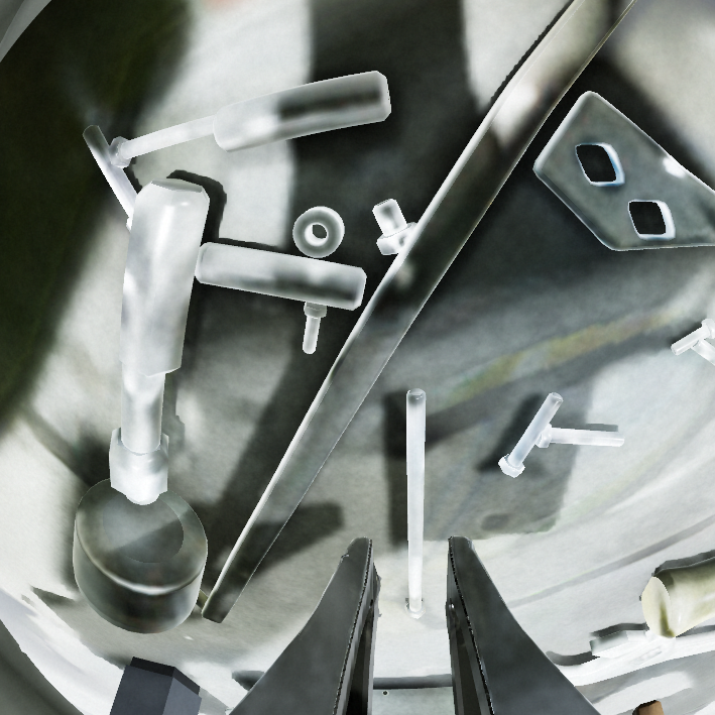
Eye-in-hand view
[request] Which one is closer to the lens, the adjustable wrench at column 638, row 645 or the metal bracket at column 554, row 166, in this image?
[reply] the metal bracket
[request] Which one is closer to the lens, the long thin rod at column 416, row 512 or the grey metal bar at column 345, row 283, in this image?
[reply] the grey metal bar
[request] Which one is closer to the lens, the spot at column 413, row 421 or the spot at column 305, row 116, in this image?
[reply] the spot at column 305, row 116
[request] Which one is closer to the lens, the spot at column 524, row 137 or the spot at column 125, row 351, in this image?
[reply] the spot at column 524, row 137
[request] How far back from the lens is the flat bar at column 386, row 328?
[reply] 85 mm
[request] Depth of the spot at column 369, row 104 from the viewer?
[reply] 67 mm
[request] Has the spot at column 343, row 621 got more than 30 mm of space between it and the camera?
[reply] yes
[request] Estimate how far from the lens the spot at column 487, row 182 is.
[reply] 70 mm
